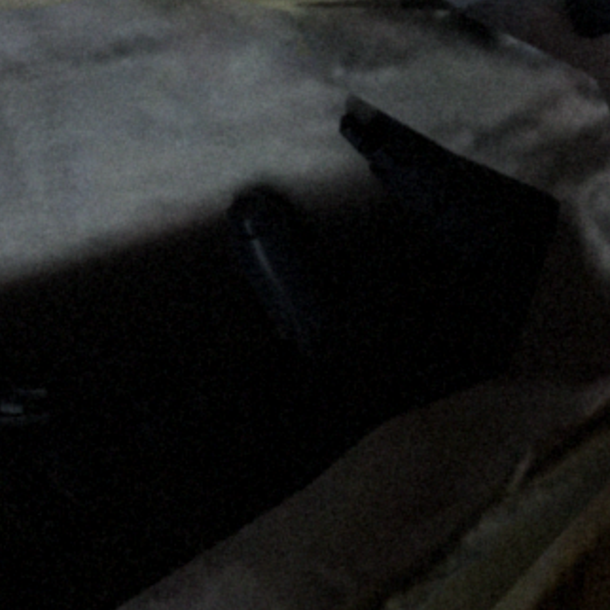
What's the length of the vector from pixel [571, 474] to pixel [71, 516]? Report lengths in centimeters. Round it. Format: JSON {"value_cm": 16}
What depth would a depth sensor at the camera report for pixel [425, 364]? Report lengths in centimeters. Round it. Format: JSON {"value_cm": 34}
Is pixel [537, 459] further away from the camera than pixel [71, 516]? Format: JSON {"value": false}
Pixel [311, 402] — depth? Report lengths in centimeters. Round it. Format: JSON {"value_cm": 36}
how far is pixel [595, 326] from pixel [537, 459] in real life
Report lengths in centimeters. Round it. Format: JSON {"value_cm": 4}
please estimate depth for pixel [595, 326]
Report lengths in centimeters. Round it. Format: JSON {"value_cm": 29}
